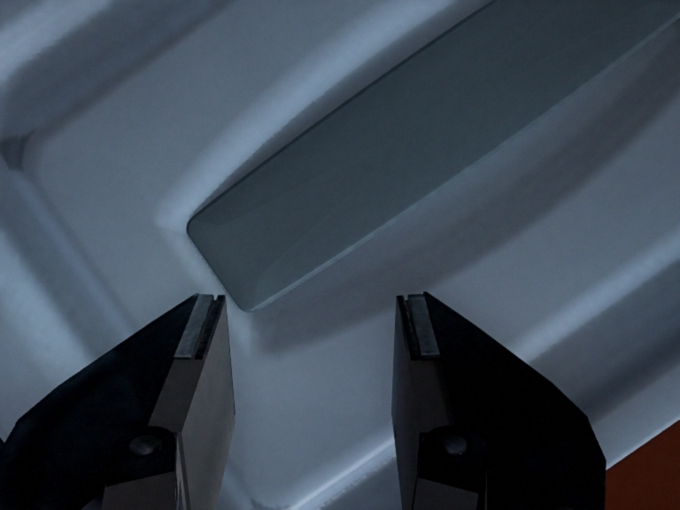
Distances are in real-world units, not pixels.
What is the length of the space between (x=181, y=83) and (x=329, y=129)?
34mm

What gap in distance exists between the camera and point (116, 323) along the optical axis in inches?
5.98

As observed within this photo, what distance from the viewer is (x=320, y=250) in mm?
150

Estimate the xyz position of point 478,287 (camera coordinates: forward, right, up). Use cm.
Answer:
(14.8, 3.1, -0.7)

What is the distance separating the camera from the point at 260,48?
14.7 centimetres

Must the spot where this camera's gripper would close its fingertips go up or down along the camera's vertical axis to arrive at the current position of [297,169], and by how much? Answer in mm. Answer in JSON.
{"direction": "up", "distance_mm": 40}

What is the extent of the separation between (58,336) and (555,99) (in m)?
0.125

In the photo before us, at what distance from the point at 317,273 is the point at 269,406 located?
3.2 cm

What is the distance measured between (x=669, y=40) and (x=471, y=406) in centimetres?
11.0

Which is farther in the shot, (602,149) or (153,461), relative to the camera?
(602,149)

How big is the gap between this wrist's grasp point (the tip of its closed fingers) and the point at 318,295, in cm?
3.0

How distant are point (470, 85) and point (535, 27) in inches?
0.77

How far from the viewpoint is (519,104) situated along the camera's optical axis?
14.9 centimetres

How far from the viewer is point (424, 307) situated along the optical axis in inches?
4.50

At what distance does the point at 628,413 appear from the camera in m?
0.147

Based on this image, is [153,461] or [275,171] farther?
[275,171]

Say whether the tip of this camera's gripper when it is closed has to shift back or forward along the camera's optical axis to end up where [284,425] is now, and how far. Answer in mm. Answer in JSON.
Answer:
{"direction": "forward", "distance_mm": 24}

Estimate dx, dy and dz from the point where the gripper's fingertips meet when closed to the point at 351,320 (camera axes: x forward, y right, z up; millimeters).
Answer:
(24, 8, 6)

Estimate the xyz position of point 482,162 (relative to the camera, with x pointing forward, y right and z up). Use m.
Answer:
(0.151, 0.032, 0.021)

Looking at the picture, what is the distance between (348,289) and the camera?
152 mm

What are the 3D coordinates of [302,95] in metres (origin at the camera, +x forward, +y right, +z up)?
(0.150, -0.008, 0.036)

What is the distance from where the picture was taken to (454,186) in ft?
0.499

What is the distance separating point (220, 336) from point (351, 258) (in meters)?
0.047

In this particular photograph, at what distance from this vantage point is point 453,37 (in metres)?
0.149
